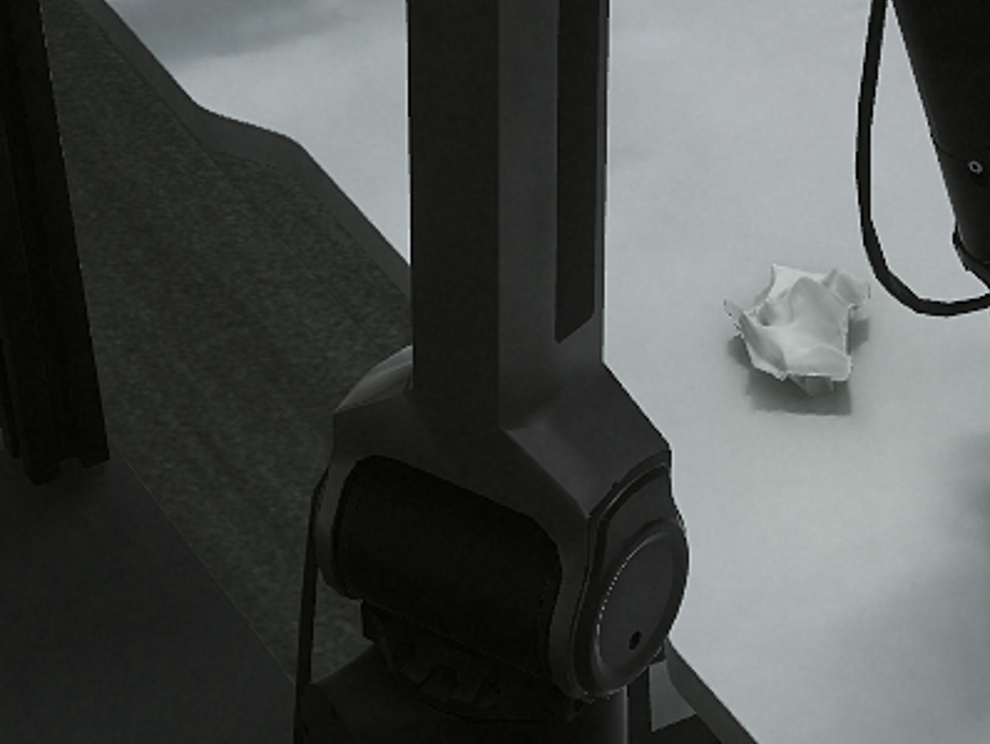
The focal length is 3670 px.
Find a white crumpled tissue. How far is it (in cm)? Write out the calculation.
Position in the image: (802, 302)
Edges: (723, 307), (847, 337)
Size in pixels = √((847 − 723)² + (337 − 307)²) = 128 px
Real size ≈ 4.9 cm
Distance from the camera = focal length × real size / size in pixels = 3670 × 4.9 / 128 = 140.5 cm
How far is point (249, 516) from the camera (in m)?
2.536
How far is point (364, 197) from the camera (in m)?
1.499
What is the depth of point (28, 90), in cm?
122.8
